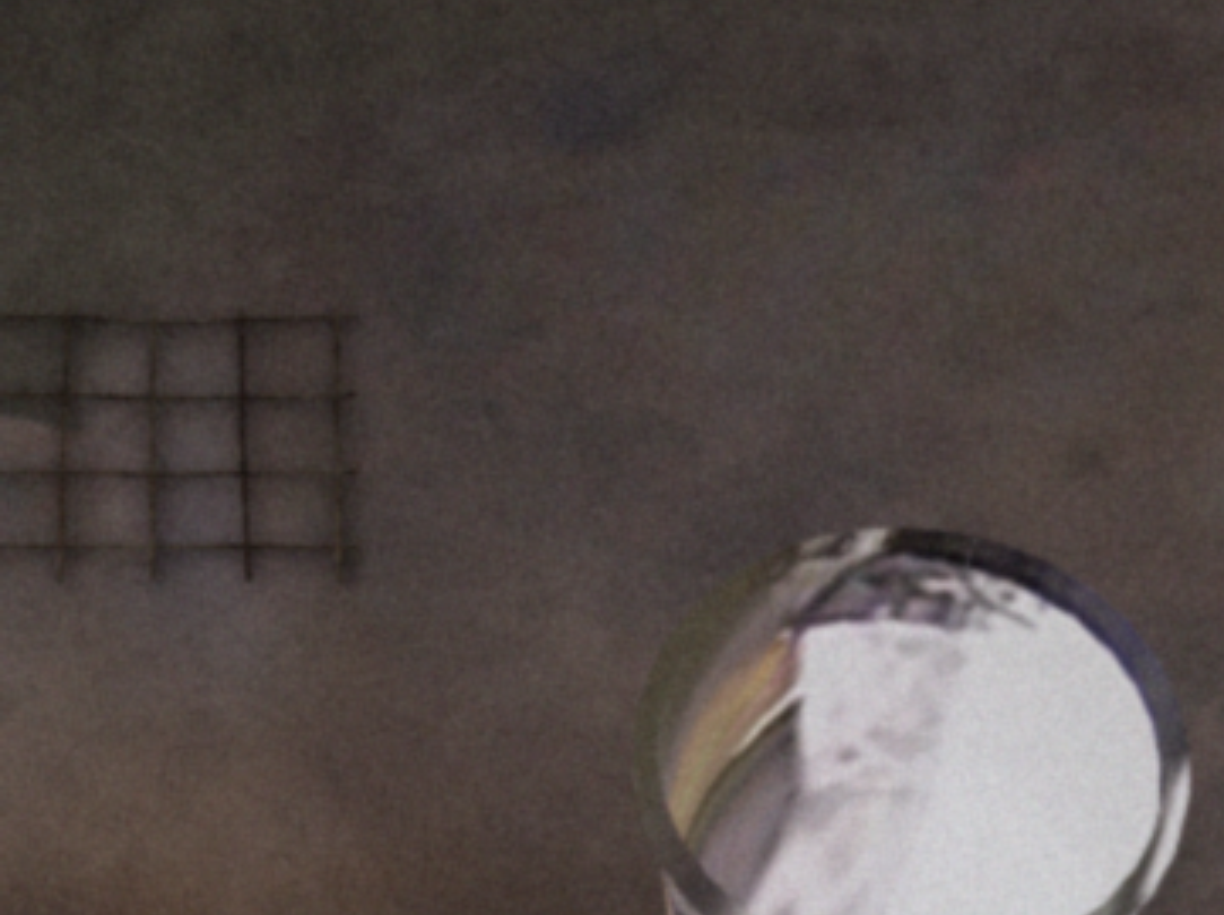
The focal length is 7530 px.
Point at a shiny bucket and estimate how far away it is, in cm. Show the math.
Position in the image: (900, 787)
Edge pixels: (665, 890), (1189, 768)
Size in pixels = √((1189 - 665)² + (890 - 768)²) = 538 px
True size ≈ 30.5 cm
Depth = focal length × true size / size in pixels = 7530 × 30.5 / 538 = 426.9 cm
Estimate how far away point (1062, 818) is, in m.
4.435
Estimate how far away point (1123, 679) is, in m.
4.304
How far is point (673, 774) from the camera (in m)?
4.301
